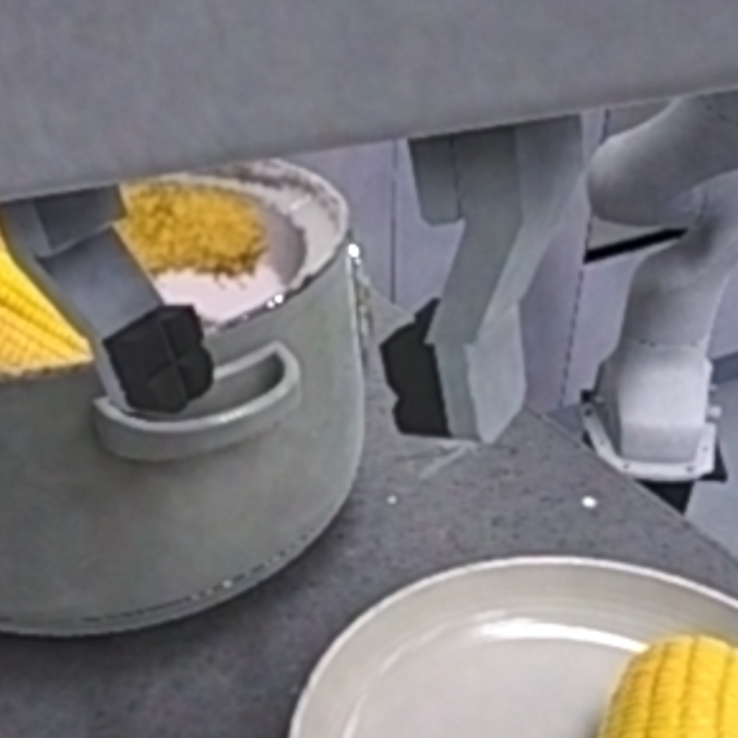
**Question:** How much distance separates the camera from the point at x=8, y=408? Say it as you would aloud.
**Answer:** Two hundred seventy millimetres

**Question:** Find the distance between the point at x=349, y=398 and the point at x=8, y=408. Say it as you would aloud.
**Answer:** One hundred forty-nine millimetres

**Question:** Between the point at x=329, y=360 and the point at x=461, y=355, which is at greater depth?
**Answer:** The point at x=329, y=360

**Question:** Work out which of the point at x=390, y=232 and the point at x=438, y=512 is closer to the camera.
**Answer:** The point at x=438, y=512

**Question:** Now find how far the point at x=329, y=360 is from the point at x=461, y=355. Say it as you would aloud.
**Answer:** Two hundred twenty-four millimetres

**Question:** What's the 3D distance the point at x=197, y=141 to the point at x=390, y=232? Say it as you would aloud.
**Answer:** One thousand three hundred forty-five millimetres

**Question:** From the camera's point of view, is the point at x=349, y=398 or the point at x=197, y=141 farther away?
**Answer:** The point at x=349, y=398

